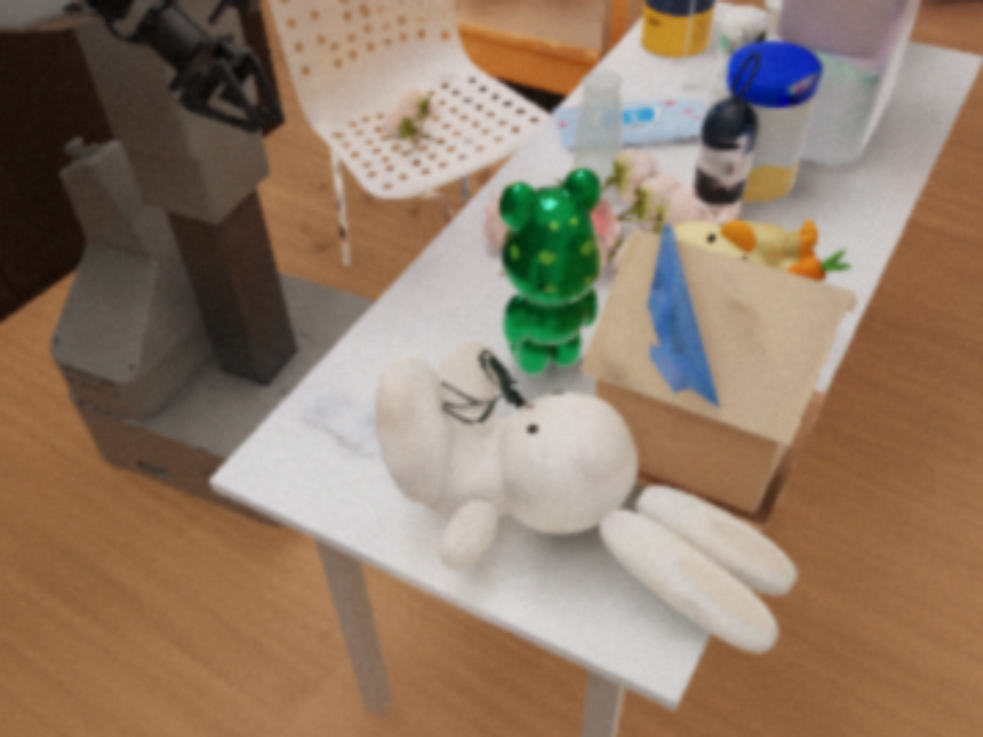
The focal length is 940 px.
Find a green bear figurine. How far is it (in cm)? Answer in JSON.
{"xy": [548, 216], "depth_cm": 101.3}
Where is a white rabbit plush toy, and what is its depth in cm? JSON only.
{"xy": [589, 451], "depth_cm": 95.2}
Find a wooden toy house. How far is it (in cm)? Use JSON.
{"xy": [755, 360], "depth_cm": 94.0}
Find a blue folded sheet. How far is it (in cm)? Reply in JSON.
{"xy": [677, 368], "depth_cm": 96.4}
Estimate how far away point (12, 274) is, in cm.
234.9
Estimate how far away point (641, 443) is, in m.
1.061
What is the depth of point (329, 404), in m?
1.187
